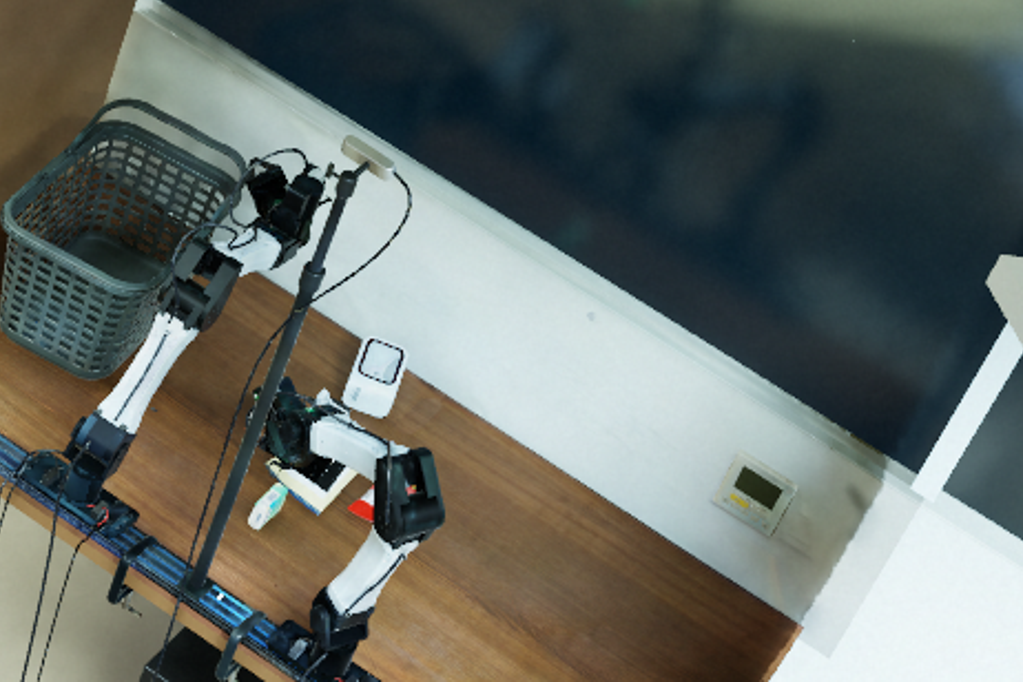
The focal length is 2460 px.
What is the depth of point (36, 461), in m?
4.021
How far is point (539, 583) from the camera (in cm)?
425.6
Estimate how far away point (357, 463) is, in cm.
371.4
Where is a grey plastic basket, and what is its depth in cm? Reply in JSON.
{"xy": [69, 311], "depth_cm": 417.0}
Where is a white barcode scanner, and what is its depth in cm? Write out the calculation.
Pixel: (364, 393)
Edges: (363, 411), (388, 341)
Apparent size = √((388 - 363)² + (411 - 341)²) = 74 px
Actual size ≈ 13.8 cm
Depth = focal length · actual size / apparent size = 2460 · 13.8 / 74 = 458.8 cm
